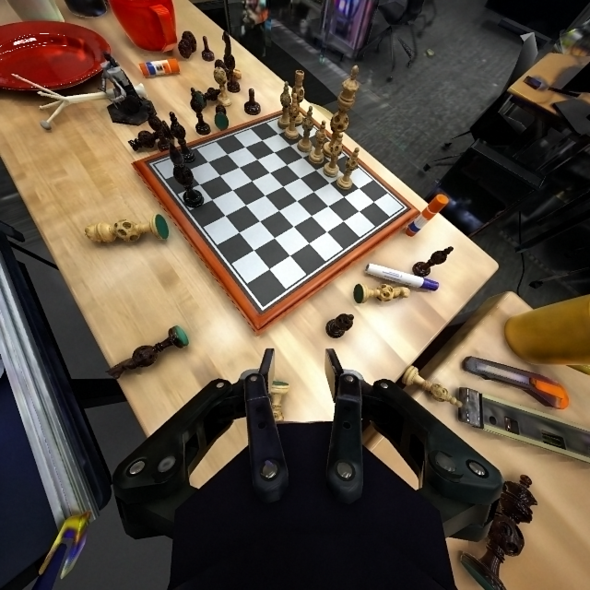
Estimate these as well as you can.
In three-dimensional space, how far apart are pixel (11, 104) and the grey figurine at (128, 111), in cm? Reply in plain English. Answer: Close to 20.7cm.
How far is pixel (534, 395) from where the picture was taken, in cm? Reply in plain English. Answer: It's roughly 29.5cm from the lens.
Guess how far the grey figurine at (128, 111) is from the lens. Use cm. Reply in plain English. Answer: Its depth is about 42.1cm.
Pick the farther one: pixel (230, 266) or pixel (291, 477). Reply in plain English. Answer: Pixel (230, 266) is farther.
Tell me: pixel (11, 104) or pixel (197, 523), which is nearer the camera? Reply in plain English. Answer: Pixel (197, 523) is in front.
